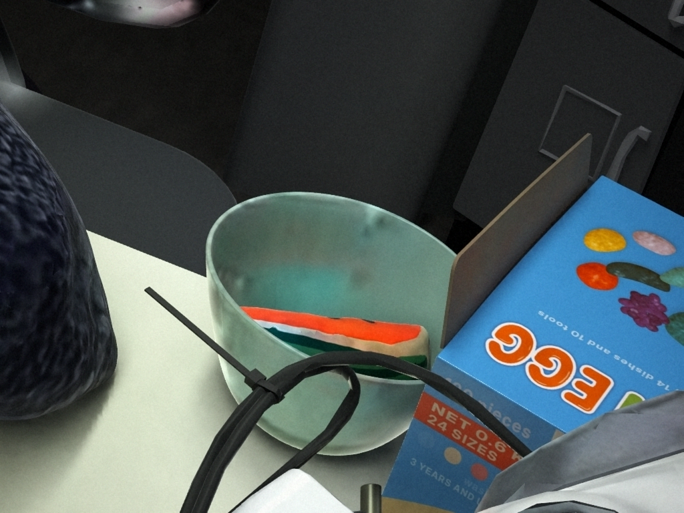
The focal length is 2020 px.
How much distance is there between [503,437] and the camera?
2.528ft

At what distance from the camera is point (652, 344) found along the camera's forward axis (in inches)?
38.42

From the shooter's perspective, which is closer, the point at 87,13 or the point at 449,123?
the point at 87,13

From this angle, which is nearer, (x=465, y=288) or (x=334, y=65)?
(x=465, y=288)

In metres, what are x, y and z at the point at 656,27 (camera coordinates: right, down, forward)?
(0.367, -0.267, 2.361)

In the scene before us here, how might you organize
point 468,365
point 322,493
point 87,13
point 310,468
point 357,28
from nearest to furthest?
point 322,493 → point 468,365 → point 310,468 → point 87,13 → point 357,28

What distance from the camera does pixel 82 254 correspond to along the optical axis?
102.0 cm

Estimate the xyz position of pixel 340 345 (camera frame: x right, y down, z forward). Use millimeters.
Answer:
(-1, 48, 1088)

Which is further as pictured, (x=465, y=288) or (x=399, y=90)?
(x=399, y=90)

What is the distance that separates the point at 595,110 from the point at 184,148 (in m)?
0.650

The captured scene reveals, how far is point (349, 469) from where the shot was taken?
3.628 feet

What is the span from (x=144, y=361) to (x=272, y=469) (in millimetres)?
102

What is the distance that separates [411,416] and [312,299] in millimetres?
128

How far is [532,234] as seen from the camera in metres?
1.011

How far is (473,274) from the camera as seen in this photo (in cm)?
94.3

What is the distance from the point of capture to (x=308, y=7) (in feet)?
8.565

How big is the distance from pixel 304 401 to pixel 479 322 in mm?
134

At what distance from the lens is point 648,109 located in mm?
2397

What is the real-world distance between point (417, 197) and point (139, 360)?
1.650 m

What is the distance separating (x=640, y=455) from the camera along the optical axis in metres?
0.630

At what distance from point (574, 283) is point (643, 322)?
0.039 meters

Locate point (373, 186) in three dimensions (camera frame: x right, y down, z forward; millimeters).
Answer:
(42, -95, 2752)

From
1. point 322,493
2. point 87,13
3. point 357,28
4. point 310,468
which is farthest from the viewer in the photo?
point 357,28
